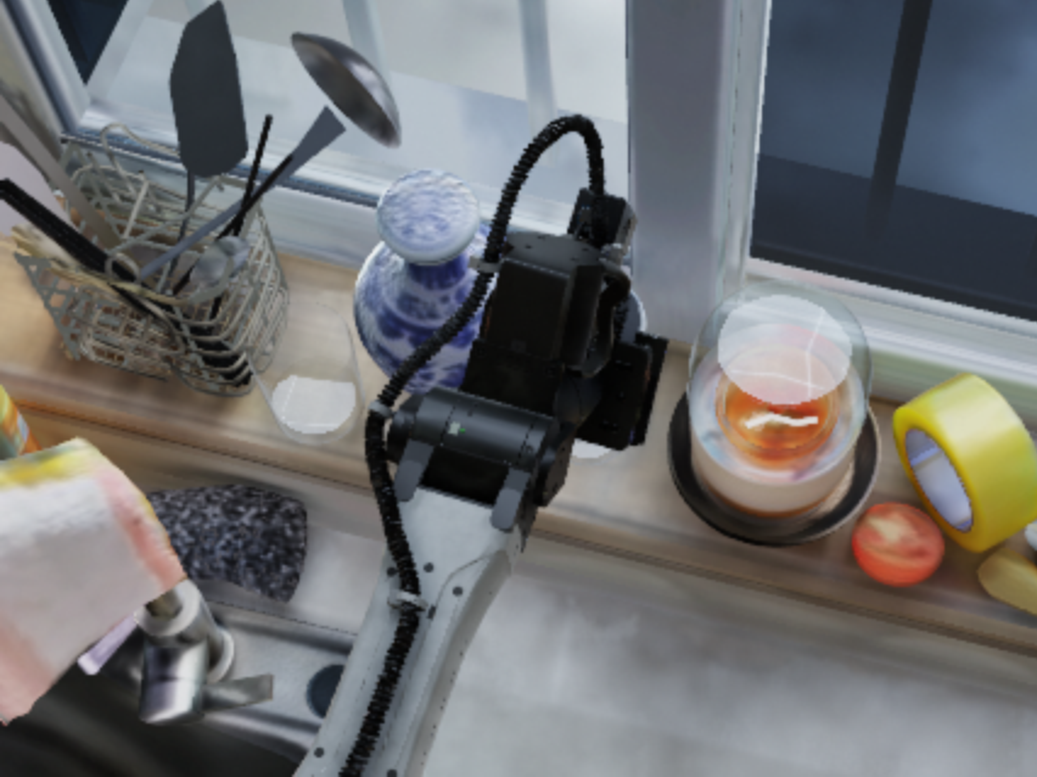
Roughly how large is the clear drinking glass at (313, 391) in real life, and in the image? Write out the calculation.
Physical span ≈ 10.2 cm
Edge pixels: (284, 304), (330, 440)
Span in pixels = sqrt((330 - 284)^2 + (440 - 304)^2) = 144 px
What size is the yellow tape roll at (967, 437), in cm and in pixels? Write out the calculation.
Physical span ≈ 11.1 cm
Edge pixels: (928, 389), (1014, 532)
Span in pixels = sqrt((1014 - 928)^2 + (532 - 389)^2) = 167 px
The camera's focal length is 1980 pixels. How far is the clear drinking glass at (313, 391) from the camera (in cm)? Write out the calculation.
Distance = focal length * physical span / span in pixels = 1980 * 10.2 / 144 = 140.2 cm
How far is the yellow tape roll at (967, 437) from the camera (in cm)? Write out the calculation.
Distance = focal length * physical span / span in pixels = 1980 * 11.1 / 167 = 131.6 cm
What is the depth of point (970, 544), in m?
1.345
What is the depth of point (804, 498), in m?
1.297
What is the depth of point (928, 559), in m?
1.349
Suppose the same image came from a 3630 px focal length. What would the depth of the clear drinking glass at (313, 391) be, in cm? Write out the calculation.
Distance = focal length * physical span / span in pixels = 3630 * 10.2 / 144 = 257.1 cm
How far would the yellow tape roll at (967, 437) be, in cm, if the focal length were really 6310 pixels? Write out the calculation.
Distance = focal length * physical span / span in pixels = 6310 * 11.1 / 167 = 419.4 cm
